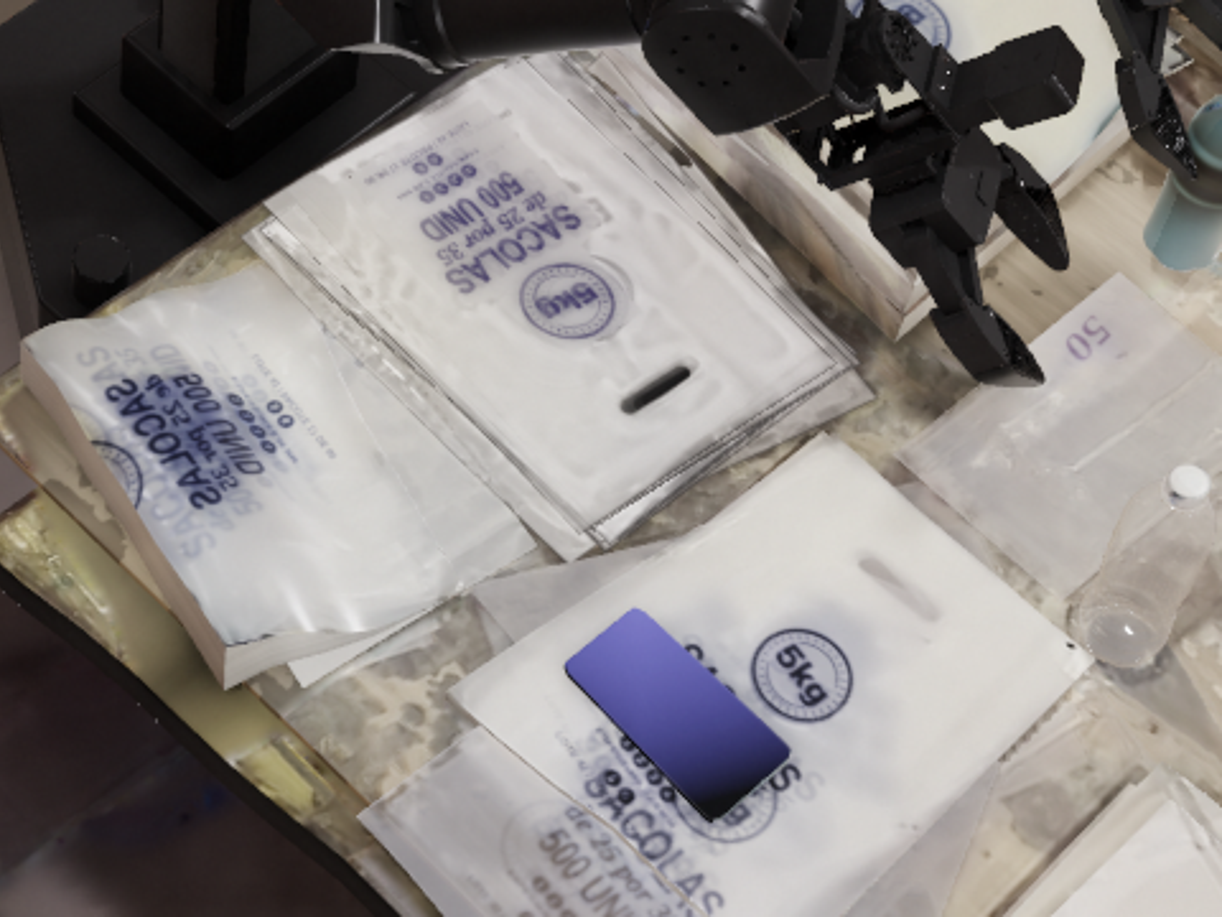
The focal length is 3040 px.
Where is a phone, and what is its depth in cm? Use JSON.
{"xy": [681, 704], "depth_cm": 203.5}
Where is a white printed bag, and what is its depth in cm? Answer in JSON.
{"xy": [492, 304], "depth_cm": 220.9}
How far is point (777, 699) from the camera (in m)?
2.059
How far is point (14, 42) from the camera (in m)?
2.913
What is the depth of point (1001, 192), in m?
1.885
